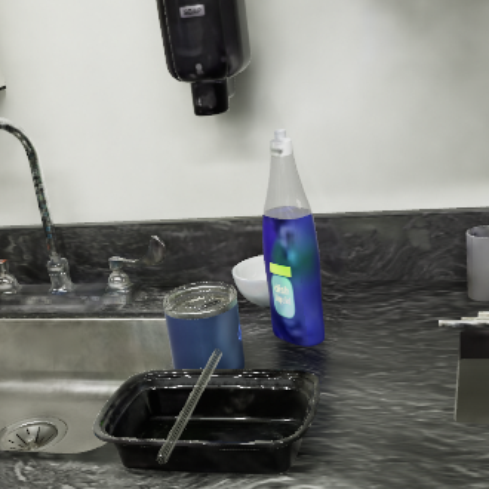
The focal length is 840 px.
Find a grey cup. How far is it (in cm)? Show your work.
Location: (488, 245)
Opposite edges: (487, 225), (487, 301)
Size in the image = 301 - 225 = 76 px
Actual size ≈ 10.6 cm
Distance = focal length · actual size / size in the image = 840 · 10.6 / 76 = 117.2 cm
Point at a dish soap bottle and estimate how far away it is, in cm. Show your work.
Location: (286, 205)
Opposite edges: (280, 129), (299, 344)
Size in the image = √((299 - 280)² + (344 - 129)²) = 216 px
Actual size ≈ 27.1 cm
Distance = focal length · actual size / size in the image = 840 · 27.1 / 216 = 105.4 cm
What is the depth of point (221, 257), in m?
1.322
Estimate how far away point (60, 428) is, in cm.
128.6
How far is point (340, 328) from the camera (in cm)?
112.8
